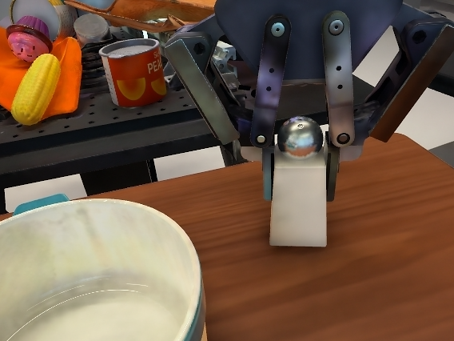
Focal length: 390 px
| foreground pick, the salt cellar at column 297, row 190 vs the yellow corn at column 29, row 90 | the salt cellar |
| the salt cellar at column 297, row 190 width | 2.9 centimeters |
